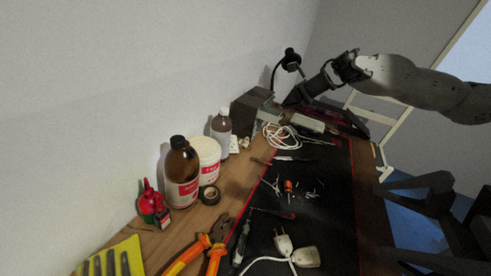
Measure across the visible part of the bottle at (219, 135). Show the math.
True span ≈ 6.3 cm
Opposite edges: (210, 135), (230, 135)
Span in pixels = 230 − 210 = 20 px
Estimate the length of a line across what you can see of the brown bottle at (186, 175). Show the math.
True span ≈ 7.4 cm
Opposite edges: (164, 175), (199, 175)
Span in pixels = 199 − 164 = 35 px
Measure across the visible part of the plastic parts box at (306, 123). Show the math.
True span ≈ 15.4 cm
Opposite edges: (291, 118), (323, 130)
Span in pixels = √((323 − 291)² + (130 − 118)²) = 34 px
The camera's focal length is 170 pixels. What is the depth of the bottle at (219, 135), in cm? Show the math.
Distance = focal length × true span ÷ span in pixels = 170 × 6.3 ÷ 20 = 53.5 cm
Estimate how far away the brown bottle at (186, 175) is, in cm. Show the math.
Distance = focal length × true span ÷ span in pixels = 170 × 7.4 ÷ 35 = 35.9 cm
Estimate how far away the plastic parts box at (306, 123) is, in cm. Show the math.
Distance = focal length × true span ÷ span in pixels = 170 × 15.4 ÷ 34 = 77.0 cm
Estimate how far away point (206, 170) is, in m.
0.472
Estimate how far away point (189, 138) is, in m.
0.504
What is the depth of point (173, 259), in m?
0.359
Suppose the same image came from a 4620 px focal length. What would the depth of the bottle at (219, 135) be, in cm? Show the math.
Distance = focal length × true span ÷ span in pixels = 4620 × 6.3 ÷ 20 = 1455.3 cm
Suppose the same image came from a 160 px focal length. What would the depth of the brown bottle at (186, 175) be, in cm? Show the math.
Distance = focal length × true span ÷ span in pixels = 160 × 7.4 ÷ 35 = 33.8 cm
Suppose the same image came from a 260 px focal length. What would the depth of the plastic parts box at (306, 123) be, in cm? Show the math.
Distance = focal length × true span ÷ span in pixels = 260 × 15.4 ÷ 34 = 117.8 cm
